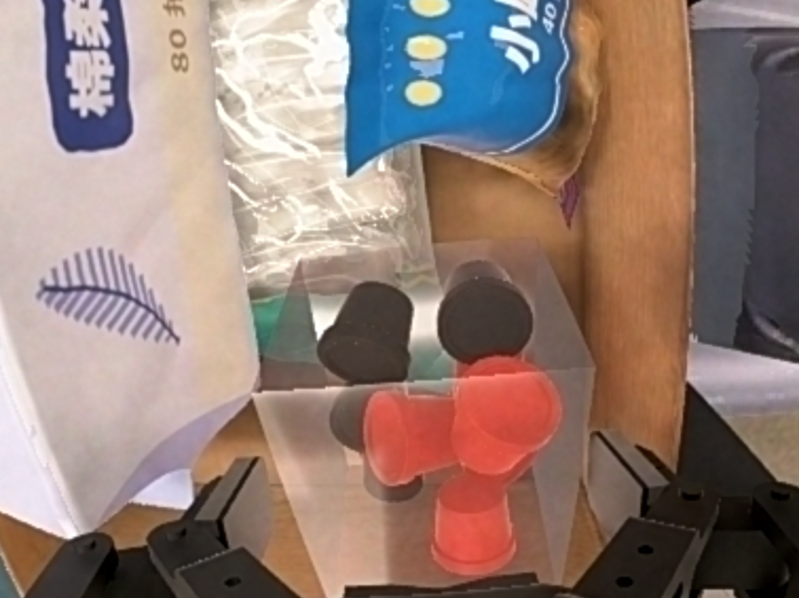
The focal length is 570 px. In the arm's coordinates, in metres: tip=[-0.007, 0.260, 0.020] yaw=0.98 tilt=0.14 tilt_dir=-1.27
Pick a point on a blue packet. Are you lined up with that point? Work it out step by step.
Blue packet: pixel (525, 85)
Spot straight below the gripper: (433, 418)
Offset right in the image ~ 0.031 m
Offset up in the image ~ 0.100 m
Image right, in the arm's axes = (cos(yaw), sin(yaw)) = (cos(0.98), sin(0.98)) = (0.557, 0.830)
Image up, in the arm's axes = (-sin(yaw), cos(yaw)) = (-0.830, 0.557)
Move = offset right * image right + offset up * image up = 0.031 * (0.557, 0.830) + 0.100 * (-0.830, 0.557) = (-0.066, 0.081) m
New position = tip + move = (-0.007, 0.260) + (-0.066, 0.081) = (-0.073, 0.341) m
Length of the move = sqrt((-0.066)**2 + 0.081**2) = 0.104 m
Lined up (within 0.02 m)? 0.104 >= 0.02, so no
